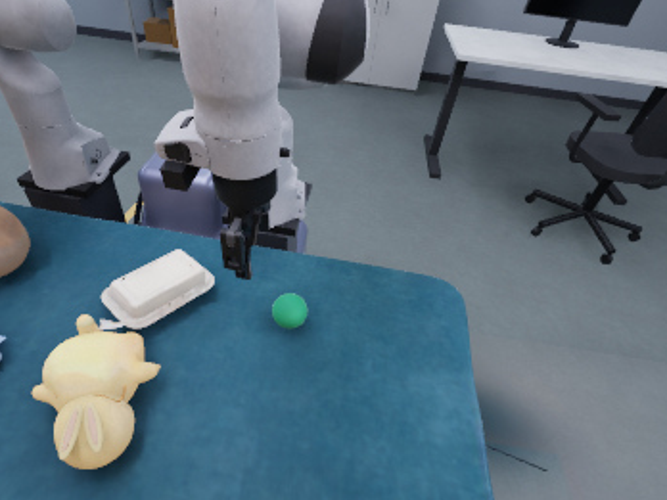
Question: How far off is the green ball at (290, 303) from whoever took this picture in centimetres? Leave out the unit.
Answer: 66.8

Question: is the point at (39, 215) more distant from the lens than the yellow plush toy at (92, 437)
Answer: yes

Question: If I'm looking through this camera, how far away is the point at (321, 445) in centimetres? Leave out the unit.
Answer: 54.5

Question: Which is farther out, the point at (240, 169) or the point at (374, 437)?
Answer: point at (374, 437)

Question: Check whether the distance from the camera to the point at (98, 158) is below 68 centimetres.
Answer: no

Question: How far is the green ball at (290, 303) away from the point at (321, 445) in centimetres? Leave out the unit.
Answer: 23.0

